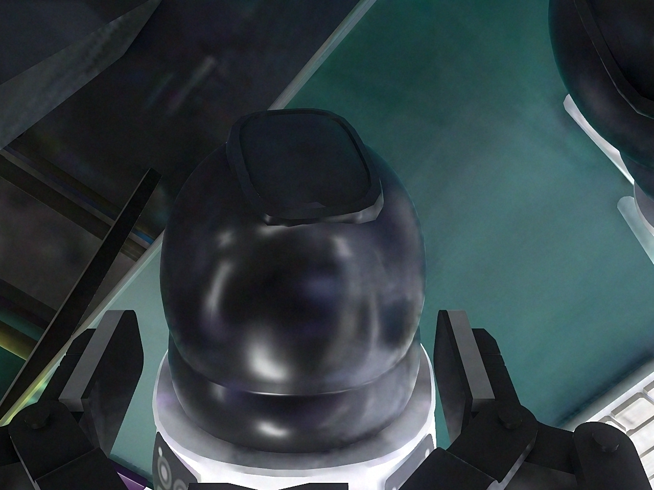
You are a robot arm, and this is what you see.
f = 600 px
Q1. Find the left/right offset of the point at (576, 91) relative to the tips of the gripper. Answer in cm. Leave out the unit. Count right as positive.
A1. 7.7

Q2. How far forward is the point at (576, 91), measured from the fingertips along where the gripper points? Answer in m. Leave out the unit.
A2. 0.015

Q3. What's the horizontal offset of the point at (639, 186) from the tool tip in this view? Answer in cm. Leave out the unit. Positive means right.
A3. 10.4

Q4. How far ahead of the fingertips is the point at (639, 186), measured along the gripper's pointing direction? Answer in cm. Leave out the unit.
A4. 1.9

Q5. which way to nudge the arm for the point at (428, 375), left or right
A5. right

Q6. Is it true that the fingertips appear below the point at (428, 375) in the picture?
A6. no

